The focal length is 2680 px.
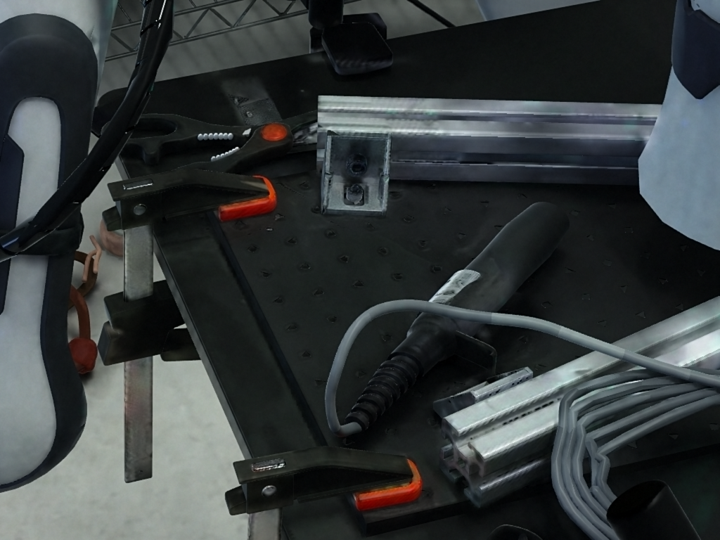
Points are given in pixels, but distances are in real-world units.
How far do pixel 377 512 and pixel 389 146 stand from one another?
0.929 ft

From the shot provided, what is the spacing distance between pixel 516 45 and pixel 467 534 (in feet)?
1.530

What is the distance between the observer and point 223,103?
1773 mm

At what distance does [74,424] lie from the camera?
4.480 feet

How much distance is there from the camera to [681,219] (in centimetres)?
157.3

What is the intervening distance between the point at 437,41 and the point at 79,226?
22.10 inches

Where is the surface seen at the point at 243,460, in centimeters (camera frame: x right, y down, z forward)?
(-6.3, 10.3, 144.6)

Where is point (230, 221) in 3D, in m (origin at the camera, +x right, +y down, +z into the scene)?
(-0.080, -0.030, 1.658)

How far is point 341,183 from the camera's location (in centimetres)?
168.1

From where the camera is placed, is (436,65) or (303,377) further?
(436,65)

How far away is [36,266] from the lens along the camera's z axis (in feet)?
4.322

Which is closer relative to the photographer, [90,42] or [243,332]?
[90,42]

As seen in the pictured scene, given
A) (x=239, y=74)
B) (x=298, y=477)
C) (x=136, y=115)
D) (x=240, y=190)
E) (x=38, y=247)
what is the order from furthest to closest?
(x=239, y=74), (x=240, y=190), (x=298, y=477), (x=38, y=247), (x=136, y=115)

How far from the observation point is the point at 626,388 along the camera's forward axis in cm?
147.1

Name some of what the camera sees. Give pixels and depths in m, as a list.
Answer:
- black scissors (304,140): 1.733 m
- black cylindrical handle (515,256): 1.592 m

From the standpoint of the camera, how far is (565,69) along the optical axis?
1808 mm

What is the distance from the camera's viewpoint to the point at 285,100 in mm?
1776

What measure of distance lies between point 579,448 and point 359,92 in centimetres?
41.4
